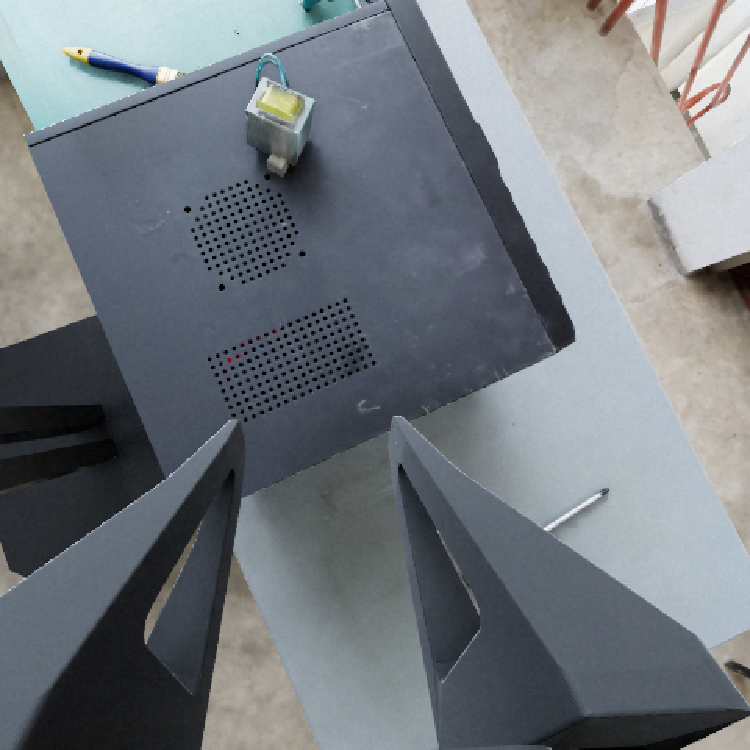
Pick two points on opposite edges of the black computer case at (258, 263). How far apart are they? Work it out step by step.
Real size ≈ 35.7 cm
Edges: (103, 329), (498, 164)
Size in pixels = √((498 − 103)² + (329 − 164)²) = 428 px
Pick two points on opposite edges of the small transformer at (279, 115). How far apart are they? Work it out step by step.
Real size ≈ 4.8 cm
Edges: (246, 107), (310, 124)
Size in pixels = √((310 − 246)² + (124 − 107)²) = 66 px
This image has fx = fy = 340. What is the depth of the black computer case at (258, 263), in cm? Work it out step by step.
Depth = focal length × real size ÷ size in pixels = 340 × 35.7 ÷ 428 = 28.4 cm
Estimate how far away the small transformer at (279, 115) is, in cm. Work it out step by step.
Depth = focal length × real size ÷ size in pixels = 340 × 4.8 ÷ 66 = 24.7 cm
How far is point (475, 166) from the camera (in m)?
0.296
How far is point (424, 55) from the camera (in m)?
0.301
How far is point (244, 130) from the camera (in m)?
0.290
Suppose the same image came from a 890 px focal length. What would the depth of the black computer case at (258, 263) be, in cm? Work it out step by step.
Depth = focal length × real size ÷ size in pixels = 890 × 35.7 ÷ 428 = 74.2 cm
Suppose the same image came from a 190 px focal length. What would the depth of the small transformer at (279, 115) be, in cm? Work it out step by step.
Depth = focal length × real size ÷ size in pixels = 190 × 4.8 ÷ 66 = 13.8 cm
